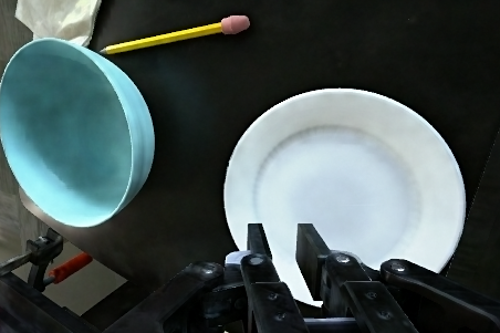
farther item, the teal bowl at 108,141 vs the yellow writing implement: the teal bowl
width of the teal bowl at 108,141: 6.8 in
